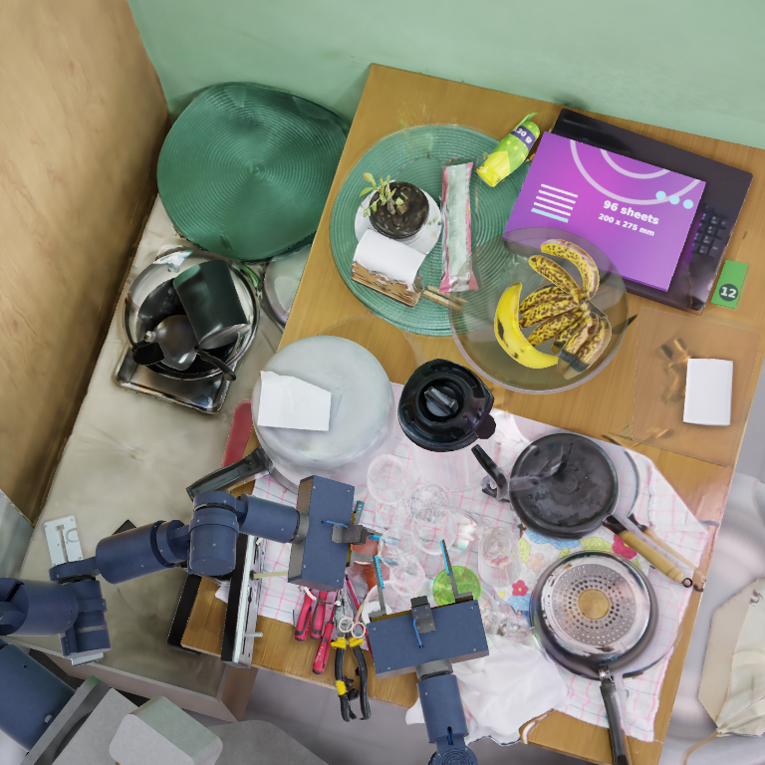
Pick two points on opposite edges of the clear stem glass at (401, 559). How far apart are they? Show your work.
Real span ≈ 5.4 cm
Edge pixels: (383, 562), (419, 558)
Span in pixels = sqrt((419 - 383)^2 + (562 - 558)^2) = 36 px
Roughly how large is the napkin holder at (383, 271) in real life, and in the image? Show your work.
Real span ≈ 12.8 cm
Edge pixels: (355, 251), (424, 284)
Span in pixels = sqrt((424 - 355)^2 + (284 - 251)^2) = 76 px
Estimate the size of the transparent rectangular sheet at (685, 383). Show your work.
Real span ≈ 23.1 cm
Edge pixels: (670, 450), (700, 319)
Span in pixels = sqrt((700 - 670)^2 + (450 - 319)^2) = 134 px
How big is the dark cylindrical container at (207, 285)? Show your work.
Real span ≈ 15.6 cm
Edge pixels: (196, 265), (226, 344)
Span in pixels = sqrt((226 - 196)^2 + (344 - 265)^2) = 85 px
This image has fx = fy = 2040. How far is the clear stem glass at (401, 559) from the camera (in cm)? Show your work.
Depth = focal length * real span / span in pixels = 2040 * 5.4 / 36 = 306.0 cm
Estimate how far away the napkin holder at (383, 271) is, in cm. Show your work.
Depth = focal length * real span / span in pixels = 2040 * 12.8 / 76 = 343.6 cm
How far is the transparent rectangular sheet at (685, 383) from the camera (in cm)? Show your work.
Depth = focal length * real span / span in pixels = 2040 * 23.1 / 134 = 351.7 cm
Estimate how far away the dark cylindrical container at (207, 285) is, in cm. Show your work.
Depth = focal length * real span / span in pixels = 2040 * 15.6 / 85 = 374.4 cm
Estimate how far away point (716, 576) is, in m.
3.342
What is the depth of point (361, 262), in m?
3.404
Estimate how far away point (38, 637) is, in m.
3.593
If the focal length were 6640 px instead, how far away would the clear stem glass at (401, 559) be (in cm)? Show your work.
Depth = focal length * real span / span in pixels = 6640 * 5.4 / 36 = 996.0 cm
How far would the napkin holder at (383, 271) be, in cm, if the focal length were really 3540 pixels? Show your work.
Depth = focal length * real span / span in pixels = 3540 * 12.8 / 76 = 596.2 cm
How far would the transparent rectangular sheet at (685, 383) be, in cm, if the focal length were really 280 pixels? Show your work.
Depth = focal length * real span / span in pixels = 280 * 23.1 / 134 = 48.3 cm
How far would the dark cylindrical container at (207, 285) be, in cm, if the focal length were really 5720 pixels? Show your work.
Depth = focal length * real span / span in pixels = 5720 * 15.6 / 85 = 1049.8 cm
